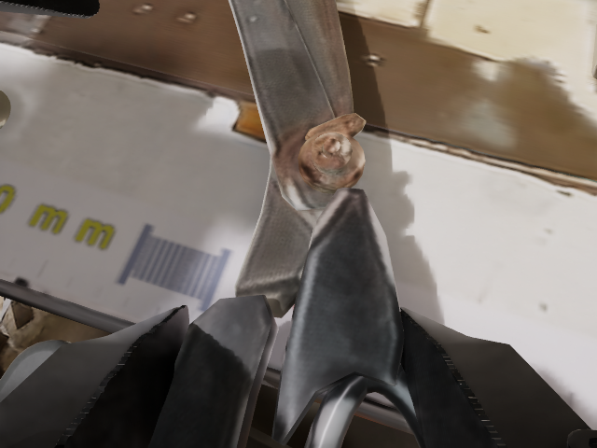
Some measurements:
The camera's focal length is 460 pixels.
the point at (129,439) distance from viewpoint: 7 cm
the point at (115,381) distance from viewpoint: 7 cm
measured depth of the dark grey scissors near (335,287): 10 cm
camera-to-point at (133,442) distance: 7 cm
